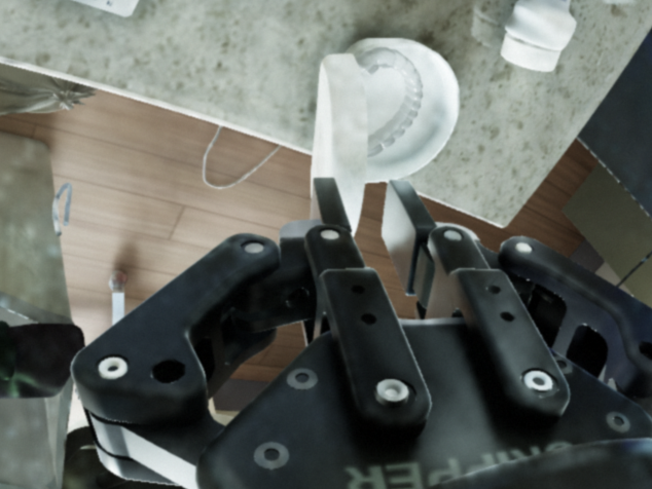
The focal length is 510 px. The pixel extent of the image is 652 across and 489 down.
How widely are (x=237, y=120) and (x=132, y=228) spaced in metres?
1.183

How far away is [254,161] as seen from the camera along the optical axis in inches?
51.93

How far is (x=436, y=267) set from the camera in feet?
0.403

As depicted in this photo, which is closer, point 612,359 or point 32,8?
point 612,359

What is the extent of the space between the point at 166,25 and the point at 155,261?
1.306 meters

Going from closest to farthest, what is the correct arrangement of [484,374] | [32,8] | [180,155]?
[484,374] → [32,8] → [180,155]

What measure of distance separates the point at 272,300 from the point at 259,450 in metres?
0.053

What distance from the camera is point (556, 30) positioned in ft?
0.744

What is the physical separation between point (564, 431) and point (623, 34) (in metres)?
0.309

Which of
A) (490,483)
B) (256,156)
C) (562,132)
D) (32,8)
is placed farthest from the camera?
(256,156)

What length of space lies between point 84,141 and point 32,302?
1.887ft

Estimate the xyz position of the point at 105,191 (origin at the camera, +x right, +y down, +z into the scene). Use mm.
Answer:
(-559, -139, 1218)

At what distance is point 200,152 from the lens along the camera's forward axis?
124.4 centimetres

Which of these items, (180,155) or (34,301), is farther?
(180,155)

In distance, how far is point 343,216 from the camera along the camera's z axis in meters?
0.140

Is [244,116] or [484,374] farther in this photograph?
[244,116]

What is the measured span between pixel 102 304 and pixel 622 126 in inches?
56.45

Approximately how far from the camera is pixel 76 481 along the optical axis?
101.6cm

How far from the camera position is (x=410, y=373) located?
79 millimetres

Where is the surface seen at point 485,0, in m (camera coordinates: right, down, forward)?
(0.086, -0.126, 0.239)

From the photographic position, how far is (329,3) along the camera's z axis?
0.711 feet

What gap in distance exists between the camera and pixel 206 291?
0.100 metres

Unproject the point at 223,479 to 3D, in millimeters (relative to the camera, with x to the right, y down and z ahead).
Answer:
(-14, 33, 66)
